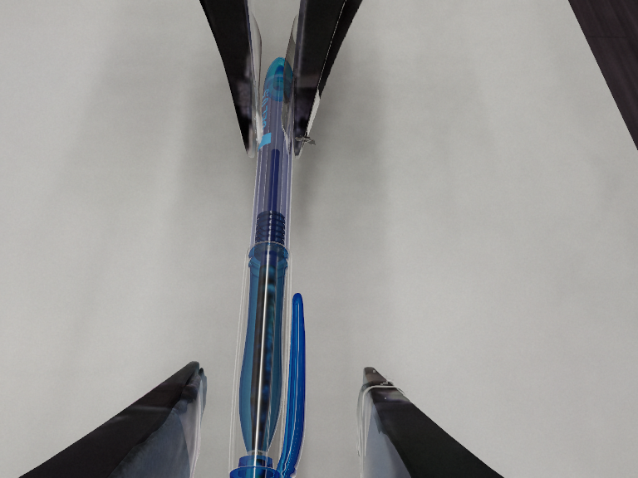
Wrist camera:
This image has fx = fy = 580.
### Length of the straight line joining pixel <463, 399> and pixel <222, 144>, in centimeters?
14.2 centimeters

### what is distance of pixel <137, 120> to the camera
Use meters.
0.257 meters

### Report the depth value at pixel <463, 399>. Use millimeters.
184 millimeters

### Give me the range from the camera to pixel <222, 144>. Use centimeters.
24.9 centimeters

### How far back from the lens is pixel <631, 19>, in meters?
1.455 meters

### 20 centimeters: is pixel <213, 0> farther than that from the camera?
no

